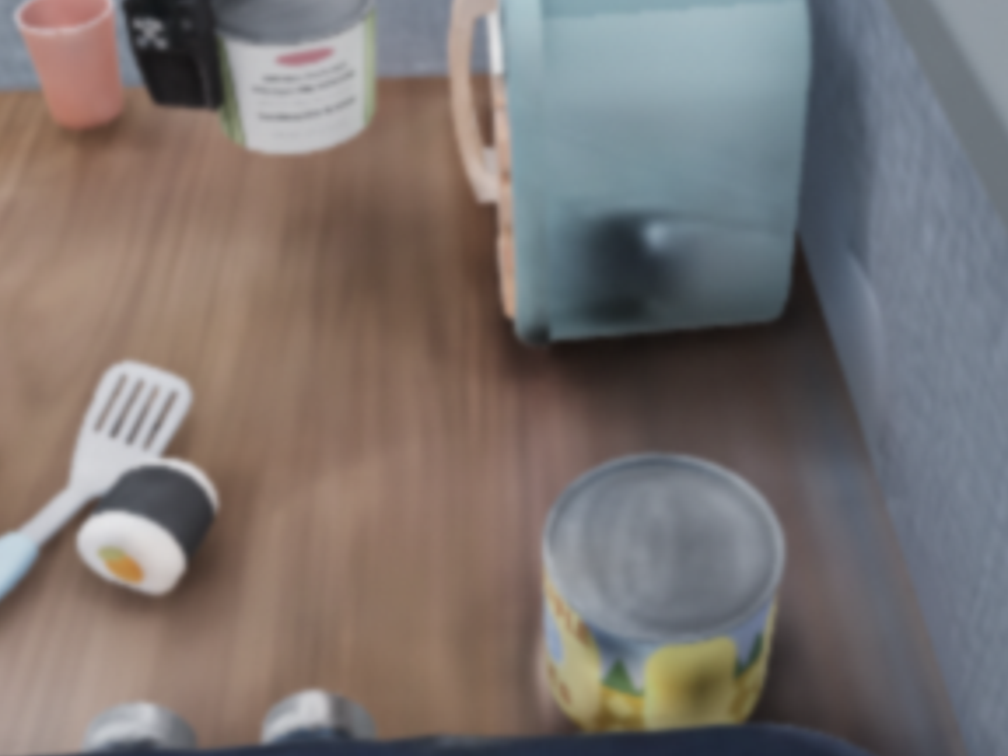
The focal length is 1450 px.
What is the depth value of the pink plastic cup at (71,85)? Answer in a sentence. The z-distance from the camera to the pink plastic cup at (71,85) is 0.644 m.
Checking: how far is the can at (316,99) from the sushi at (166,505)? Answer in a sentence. Measured in 3D, the distance from the can at (316,99) to the sushi at (166,505) is 0.168 m.
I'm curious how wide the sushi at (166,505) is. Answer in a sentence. In reality, the sushi at (166,505) is 0.032 m wide.
